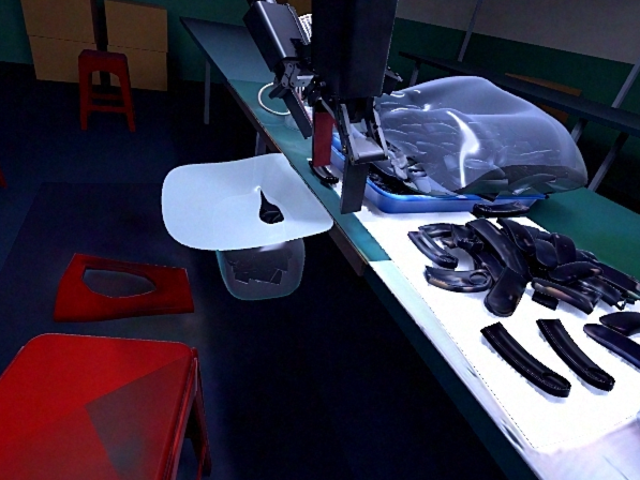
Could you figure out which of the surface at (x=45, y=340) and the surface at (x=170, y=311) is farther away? The surface at (x=170, y=311).
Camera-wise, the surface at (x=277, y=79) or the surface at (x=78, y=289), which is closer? The surface at (x=277, y=79).
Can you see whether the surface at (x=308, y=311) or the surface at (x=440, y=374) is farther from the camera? The surface at (x=308, y=311).
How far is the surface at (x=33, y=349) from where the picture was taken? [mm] 591 mm.
